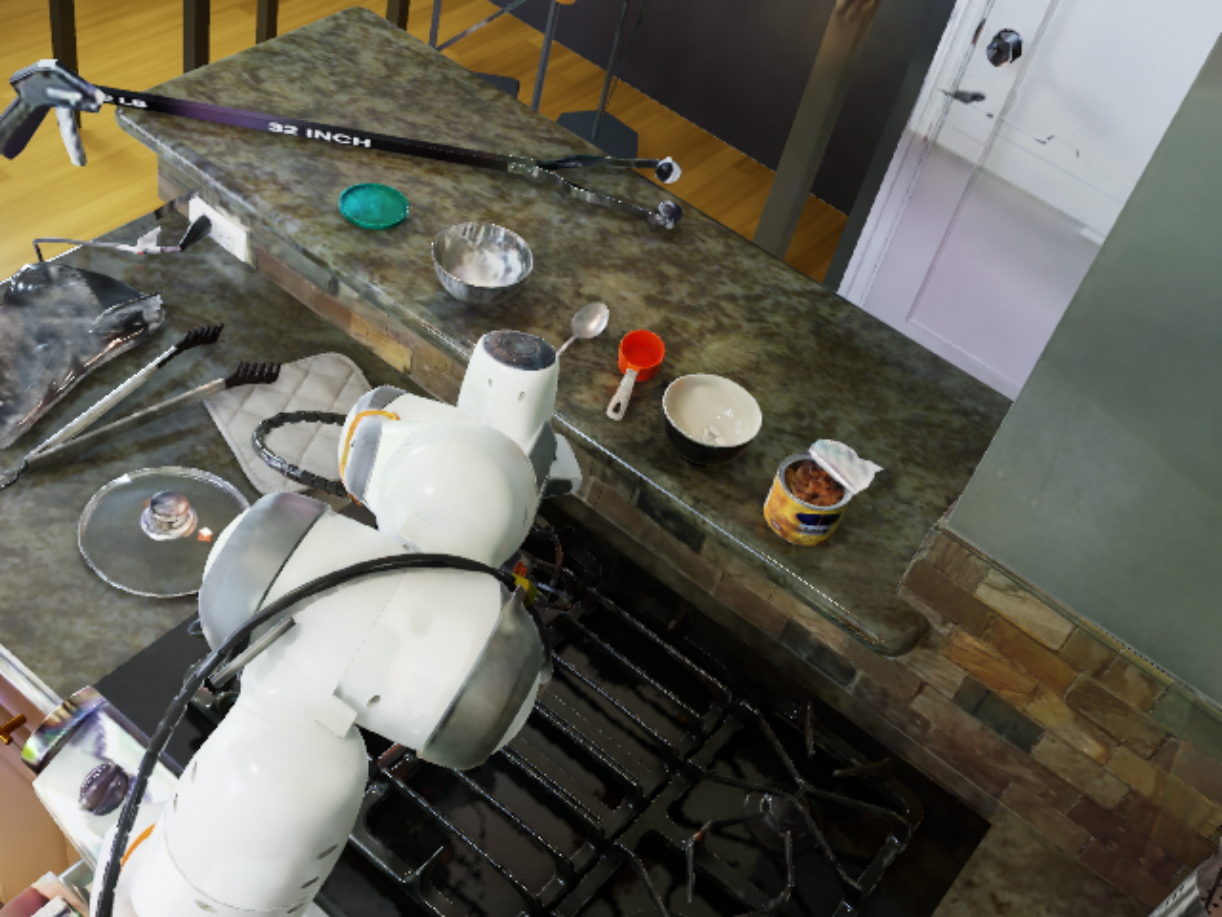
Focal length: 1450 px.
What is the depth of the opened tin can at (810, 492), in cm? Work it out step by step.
True size ≈ 12.7 cm
Edges: (780, 536), (845, 445)
Size in the image = √((845 - 780)² + (536 - 445)²) = 112 px
Distance from the camera = focal length × true size / size in the image = 1450 × 12.7 / 112 = 164.4 cm
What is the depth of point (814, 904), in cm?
147.8
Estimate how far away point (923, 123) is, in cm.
305.9
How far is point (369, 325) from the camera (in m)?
1.889
